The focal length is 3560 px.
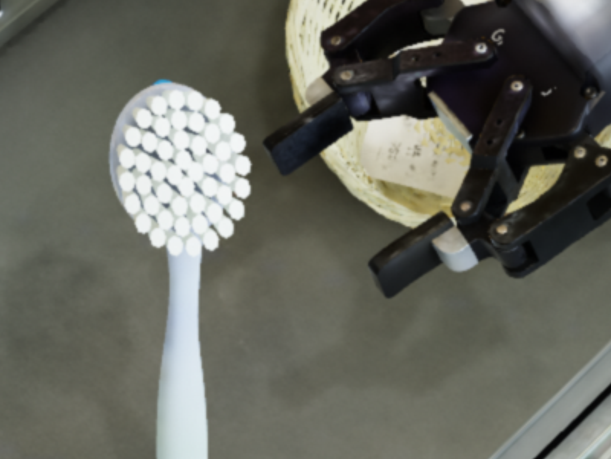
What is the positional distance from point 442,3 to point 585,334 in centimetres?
21.5

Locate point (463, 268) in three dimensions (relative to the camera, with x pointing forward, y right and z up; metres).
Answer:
(1.419, 0.063, -0.016)

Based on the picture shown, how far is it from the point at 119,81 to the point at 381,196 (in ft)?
0.559

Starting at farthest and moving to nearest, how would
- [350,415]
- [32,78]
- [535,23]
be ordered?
[32,78], [350,415], [535,23]

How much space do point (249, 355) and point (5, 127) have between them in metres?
0.173

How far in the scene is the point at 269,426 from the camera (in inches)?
62.16

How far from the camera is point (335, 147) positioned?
1625 millimetres

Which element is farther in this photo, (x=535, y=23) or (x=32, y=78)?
(x=32, y=78)

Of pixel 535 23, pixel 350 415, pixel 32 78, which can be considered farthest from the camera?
pixel 32 78

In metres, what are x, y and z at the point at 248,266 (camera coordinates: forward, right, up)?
(1.633, -0.026, -0.017)

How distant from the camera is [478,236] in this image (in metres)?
1.409

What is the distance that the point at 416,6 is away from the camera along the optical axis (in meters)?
1.475

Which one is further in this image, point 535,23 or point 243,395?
point 243,395

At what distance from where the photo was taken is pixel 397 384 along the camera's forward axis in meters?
1.597

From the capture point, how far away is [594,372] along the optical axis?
1618mm

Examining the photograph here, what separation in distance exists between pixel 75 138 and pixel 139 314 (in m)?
0.107

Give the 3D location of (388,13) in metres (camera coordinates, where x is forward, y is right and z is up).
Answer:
(1.474, 0.034, 0.090)

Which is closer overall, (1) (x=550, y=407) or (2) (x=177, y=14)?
(1) (x=550, y=407)

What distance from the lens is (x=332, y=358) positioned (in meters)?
1.604

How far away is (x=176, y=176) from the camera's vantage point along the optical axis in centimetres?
137.5

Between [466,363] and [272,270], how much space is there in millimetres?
101

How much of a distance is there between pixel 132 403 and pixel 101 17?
8.99 inches

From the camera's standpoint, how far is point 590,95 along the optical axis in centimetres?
142.9
